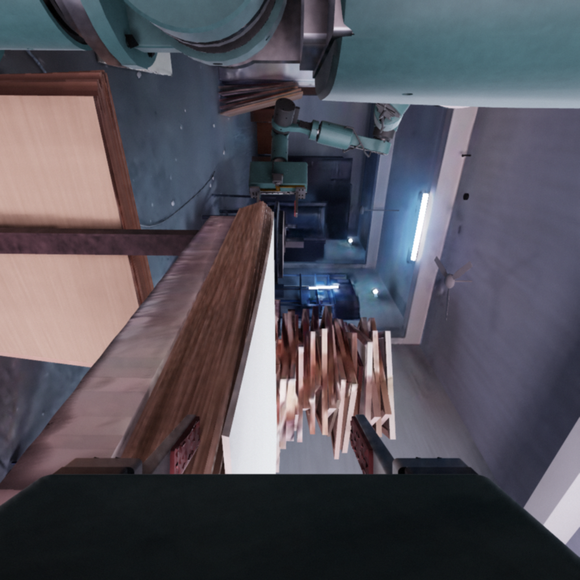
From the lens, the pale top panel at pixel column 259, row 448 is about 31.1 centimeters away.
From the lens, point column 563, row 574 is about 6.5 centimeters away.
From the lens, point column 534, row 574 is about 6.5 centimeters away.
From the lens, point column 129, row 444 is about 21.7 centimeters away.
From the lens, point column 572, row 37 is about 15.2 centimeters away.
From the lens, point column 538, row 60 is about 16.7 centimeters away.
